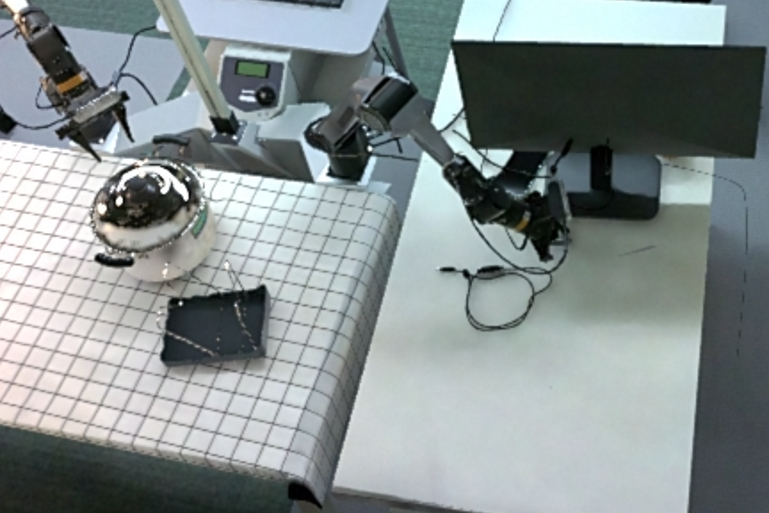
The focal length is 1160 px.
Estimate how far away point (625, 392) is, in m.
2.042
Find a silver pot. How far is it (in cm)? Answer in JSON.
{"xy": [182, 255], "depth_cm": 224.5}
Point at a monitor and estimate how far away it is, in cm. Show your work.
Pixel: (682, 104)
Edges: (468, 128), (758, 134)
Span in pixels = √((758 - 468)² + (134 - 128)²) = 290 px
Real span ≈ 55.0 cm
Distance = focal length · real span / span in pixels = 1160 · 55.0 / 290 = 220.0 cm
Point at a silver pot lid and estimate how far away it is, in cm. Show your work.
Pixel: (143, 216)
Edges: (107, 245), (186, 165)
Span in pixels = √((186 - 107)² + (245 - 165)²) = 112 px
Real span ≈ 20.9 cm
Distance = focal length · real span / span in pixels = 1160 · 20.9 / 112 = 216.5 cm
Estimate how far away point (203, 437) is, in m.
2.064
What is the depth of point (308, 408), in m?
2.083
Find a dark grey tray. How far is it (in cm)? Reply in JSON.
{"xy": [193, 328], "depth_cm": 220.8}
